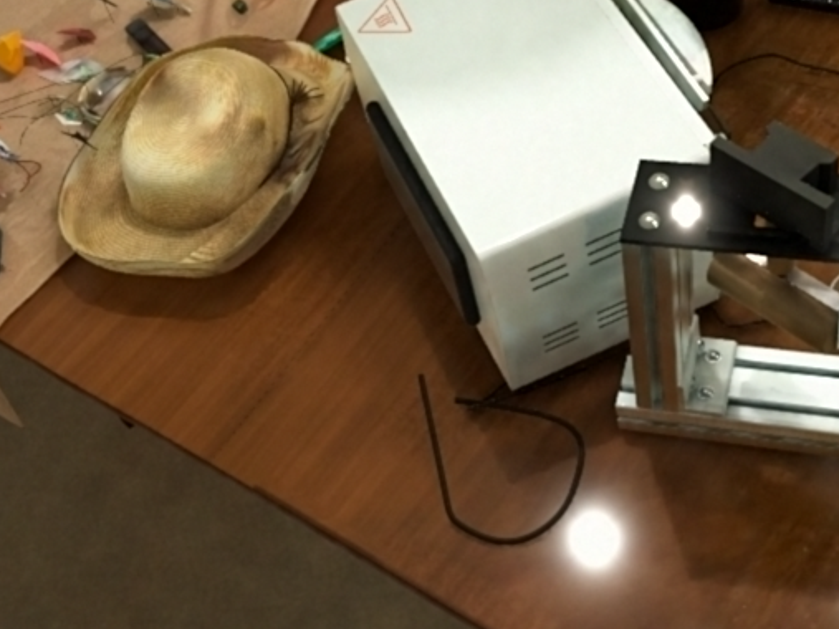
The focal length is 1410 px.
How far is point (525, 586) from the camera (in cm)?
119.6
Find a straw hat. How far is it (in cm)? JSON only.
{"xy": [199, 108], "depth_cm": 139.0}
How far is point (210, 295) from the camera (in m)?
1.435
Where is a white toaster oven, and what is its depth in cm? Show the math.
Location: (535, 53)
Opposite edges: (404, 207), (710, 71)
Size in the image = sqrt((710 - 404)^2 + (207 - 71)^2) = 335 px
Real size: about 28.4 cm
Distance = focal length * real size / size in the image = 1410 * 28.4 / 335 = 119.5 cm
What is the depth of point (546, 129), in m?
1.181
